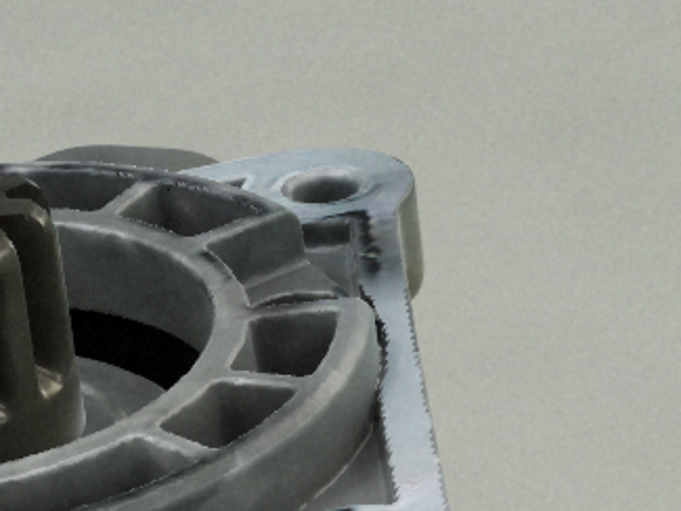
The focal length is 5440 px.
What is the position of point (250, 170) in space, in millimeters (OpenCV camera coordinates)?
(-9, -8, 534)

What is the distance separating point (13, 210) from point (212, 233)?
2.9cm

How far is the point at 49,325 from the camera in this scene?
1.609ft

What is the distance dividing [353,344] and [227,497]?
25 millimetres

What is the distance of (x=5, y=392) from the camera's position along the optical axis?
0.49 metres

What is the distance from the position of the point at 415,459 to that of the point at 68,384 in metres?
0.04

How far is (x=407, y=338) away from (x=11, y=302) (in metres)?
0.04

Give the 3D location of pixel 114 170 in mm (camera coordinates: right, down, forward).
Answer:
(-22, -8, 525)

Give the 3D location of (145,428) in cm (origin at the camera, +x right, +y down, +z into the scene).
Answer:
(-1.7, 1.5, 47.4)

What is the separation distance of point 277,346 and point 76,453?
0.03m

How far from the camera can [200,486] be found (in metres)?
0.47

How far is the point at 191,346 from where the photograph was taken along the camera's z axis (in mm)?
508

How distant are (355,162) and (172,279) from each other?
0.107ft

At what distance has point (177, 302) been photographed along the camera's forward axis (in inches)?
20.01

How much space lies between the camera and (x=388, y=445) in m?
0.48

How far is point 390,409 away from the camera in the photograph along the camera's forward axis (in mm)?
484

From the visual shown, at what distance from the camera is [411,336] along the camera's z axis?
0.50 meters

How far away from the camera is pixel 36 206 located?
48.8 cm
